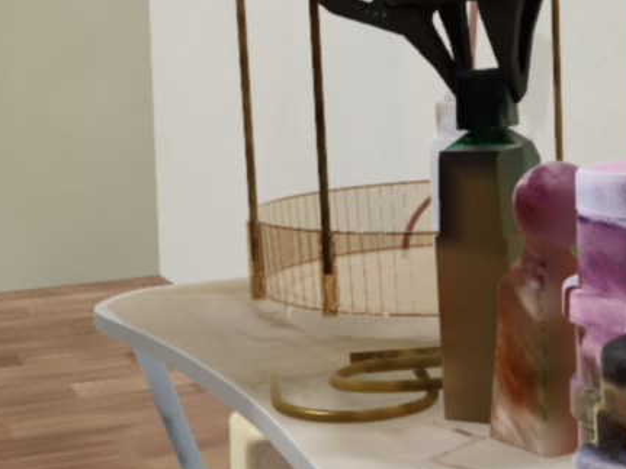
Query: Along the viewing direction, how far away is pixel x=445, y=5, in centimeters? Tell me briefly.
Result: Looks like 77.1cm.
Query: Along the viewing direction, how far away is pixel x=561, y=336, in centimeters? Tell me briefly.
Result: Looks like 51.2cm.
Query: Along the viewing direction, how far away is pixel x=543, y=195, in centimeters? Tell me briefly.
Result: Looks like 51.2cm.
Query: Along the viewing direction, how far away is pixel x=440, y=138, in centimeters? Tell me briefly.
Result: Looks like 84.7cm.
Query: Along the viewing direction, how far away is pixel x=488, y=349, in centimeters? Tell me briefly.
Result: Looks like 55.6cm.
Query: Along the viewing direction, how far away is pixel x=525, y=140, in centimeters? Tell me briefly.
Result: Looks like 76.2cm.
